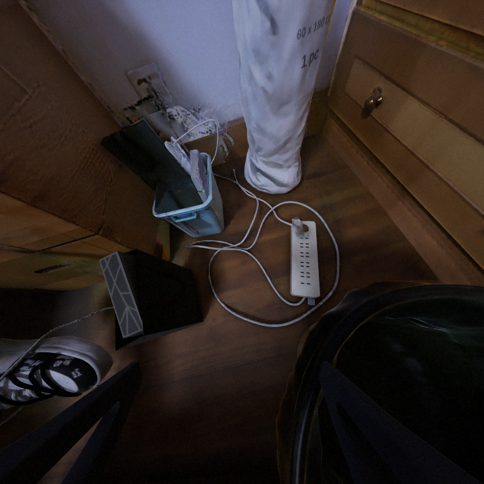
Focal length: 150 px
on the wrist cam picture how far up or down is the tall white wrapped roll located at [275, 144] from where the fingers aim
(in millimeters) Answer in JSON. Use signs: + is down.
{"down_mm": -243}
on the wrist cam picture how far up or down is pixel [266, 39] from where the fingers aim
(in millimeters) Answer in JSON. Count down as positive.
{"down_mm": -341}
What's the left-right separation from the fingertips to the dark gift bag located at [169, 293]? (in millimeters) Answer in JSON. Count right as positive.
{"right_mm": -147}
Say whether the arm needs to shift left or right to align with the white power strip. Answer in JSON.
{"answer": "right"}
